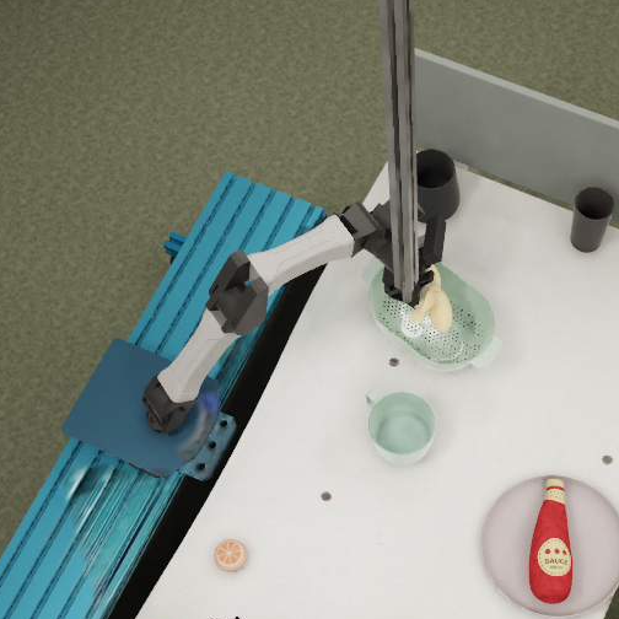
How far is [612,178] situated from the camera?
2489 mm

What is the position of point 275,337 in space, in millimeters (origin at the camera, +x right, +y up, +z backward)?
(-71, -58, -2745)

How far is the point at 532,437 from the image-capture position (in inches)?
96.10

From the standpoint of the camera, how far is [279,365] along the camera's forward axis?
2548 mm

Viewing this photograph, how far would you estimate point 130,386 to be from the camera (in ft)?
8.09

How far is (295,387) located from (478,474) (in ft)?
1.28

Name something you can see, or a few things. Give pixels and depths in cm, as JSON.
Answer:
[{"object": "green cup", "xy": [410, 426], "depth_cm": 246.6}]

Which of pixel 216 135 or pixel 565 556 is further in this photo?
pixel 216 135

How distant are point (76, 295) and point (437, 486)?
4.180 feet

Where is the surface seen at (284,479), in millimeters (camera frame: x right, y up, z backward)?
(-47, -321, -2447)

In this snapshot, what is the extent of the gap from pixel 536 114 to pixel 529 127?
48mm

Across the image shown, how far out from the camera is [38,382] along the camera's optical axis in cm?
321.5

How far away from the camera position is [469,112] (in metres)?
2.52

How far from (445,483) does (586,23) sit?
164.6cm

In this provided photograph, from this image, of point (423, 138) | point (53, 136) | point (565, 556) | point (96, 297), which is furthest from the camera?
point (53, 136)

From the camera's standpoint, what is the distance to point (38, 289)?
10.913ft

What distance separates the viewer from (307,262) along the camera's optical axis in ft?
7.22

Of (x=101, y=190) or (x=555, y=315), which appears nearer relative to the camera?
(x=555, y=315)
